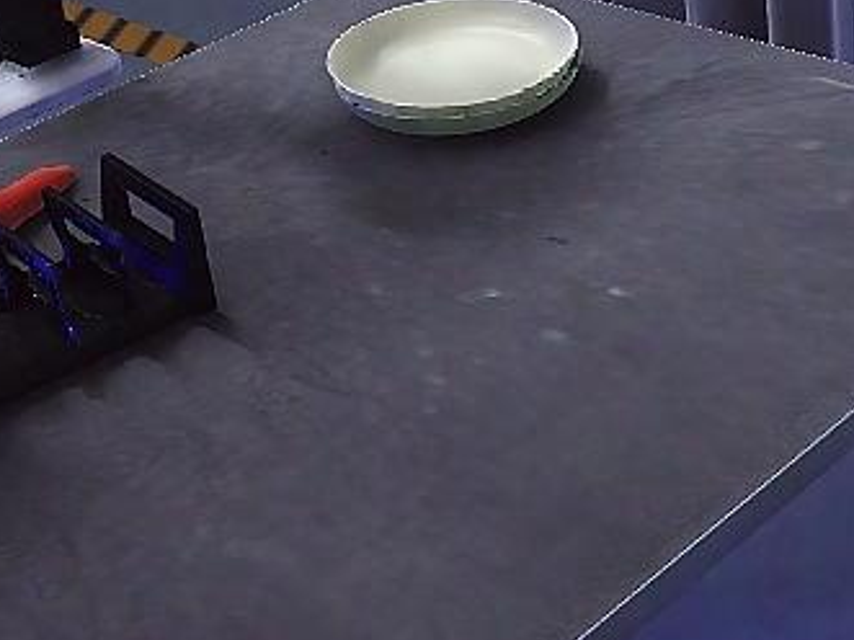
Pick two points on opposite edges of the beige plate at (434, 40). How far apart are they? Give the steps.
Actual size ≈ 19.7 cm
Edges: (327, 65), (577, 48)
Apparent size = √((577 - 327)² + (65 - 48)²) = 251 px
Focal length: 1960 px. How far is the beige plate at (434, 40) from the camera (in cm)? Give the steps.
Distance = focal length × actual size / apparent size = 1960 × 19.7 / 251 = 153.8 cm
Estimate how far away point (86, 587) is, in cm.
103.9
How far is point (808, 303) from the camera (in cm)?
122.5
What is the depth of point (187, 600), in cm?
102.1
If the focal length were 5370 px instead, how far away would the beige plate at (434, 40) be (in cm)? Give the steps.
Distance = focal length × actual size / apparent size = 5370 × 19.7 / 251 = 421.5 cm
